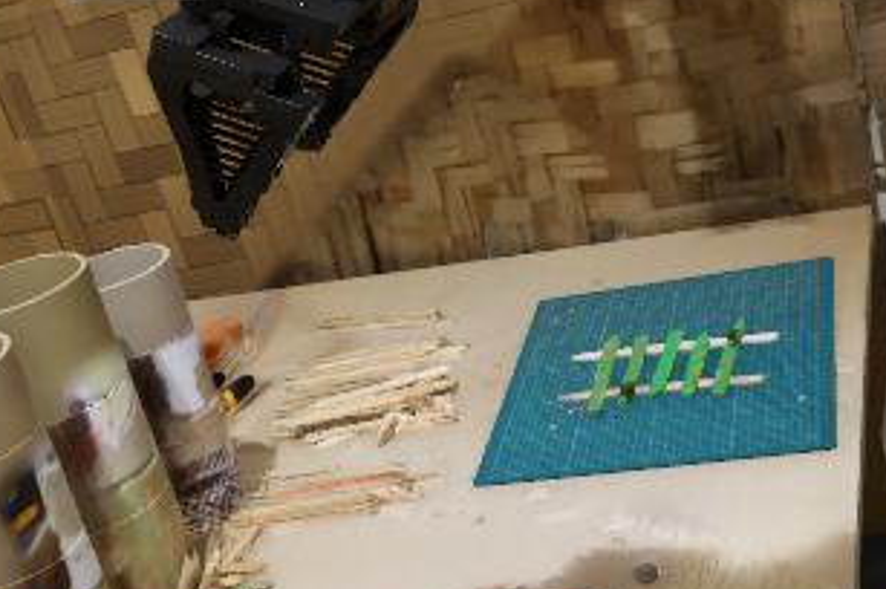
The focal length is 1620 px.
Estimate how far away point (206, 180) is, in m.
0.65
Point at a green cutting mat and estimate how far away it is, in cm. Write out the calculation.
Pixel: (535, 454)
Opposite edges: (508, 387), (836, 352)
Span in the image = √((836 - 508)² + (387 - 352)²) = 330 px
Physical span ≈ 22.0 cm
Depth = focal length × physical span / span in the image = 1620 × 22.0 / 330 = 108.0 cm
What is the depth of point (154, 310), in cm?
102.1
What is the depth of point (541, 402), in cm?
111.2
